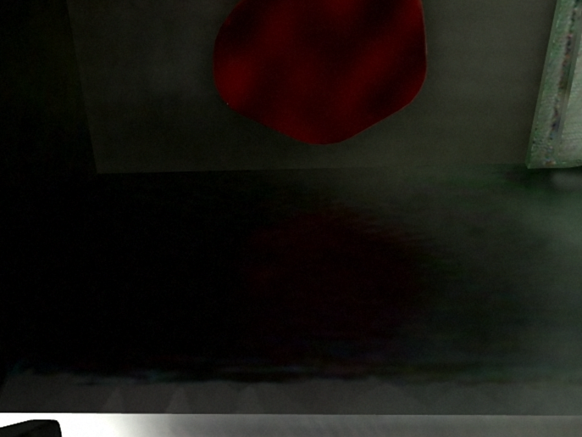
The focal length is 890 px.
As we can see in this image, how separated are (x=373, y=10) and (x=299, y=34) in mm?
14

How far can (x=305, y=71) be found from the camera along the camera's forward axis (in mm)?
172

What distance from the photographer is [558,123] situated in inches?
7.31

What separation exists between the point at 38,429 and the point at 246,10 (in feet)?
0.372

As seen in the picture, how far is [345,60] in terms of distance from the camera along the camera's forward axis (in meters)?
0.170

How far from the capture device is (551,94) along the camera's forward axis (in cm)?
18.3

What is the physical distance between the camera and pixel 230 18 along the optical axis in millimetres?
169

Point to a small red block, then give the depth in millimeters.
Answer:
(310,60), 171 millimeters

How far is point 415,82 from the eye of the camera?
6.75 inches

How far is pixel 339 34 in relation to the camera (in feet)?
0.549

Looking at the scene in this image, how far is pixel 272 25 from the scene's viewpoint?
0.550 ft

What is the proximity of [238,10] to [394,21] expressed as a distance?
0.096 feet

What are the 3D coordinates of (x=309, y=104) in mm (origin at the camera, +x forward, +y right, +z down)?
(176, 4, -22)

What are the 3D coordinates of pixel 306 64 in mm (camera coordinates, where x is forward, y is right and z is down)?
(171, 3, -30)
